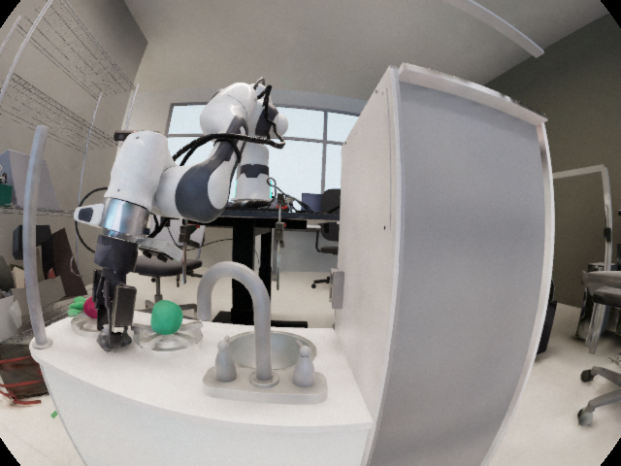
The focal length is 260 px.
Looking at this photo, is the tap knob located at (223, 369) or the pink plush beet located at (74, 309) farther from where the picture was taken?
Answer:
The pink plush beet.
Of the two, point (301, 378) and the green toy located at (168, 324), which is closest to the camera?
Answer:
Point (301, 378).
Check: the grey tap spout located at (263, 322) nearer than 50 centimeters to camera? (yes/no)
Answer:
Yes.
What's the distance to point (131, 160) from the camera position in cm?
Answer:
31.2 centimeters.
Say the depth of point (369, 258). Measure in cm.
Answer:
29.9 centimeters.
